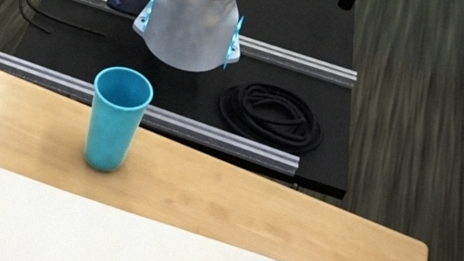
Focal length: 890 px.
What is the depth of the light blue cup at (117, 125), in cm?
123.9
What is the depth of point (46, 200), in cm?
113.7
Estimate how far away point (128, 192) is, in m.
1.178
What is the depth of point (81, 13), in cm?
170.7
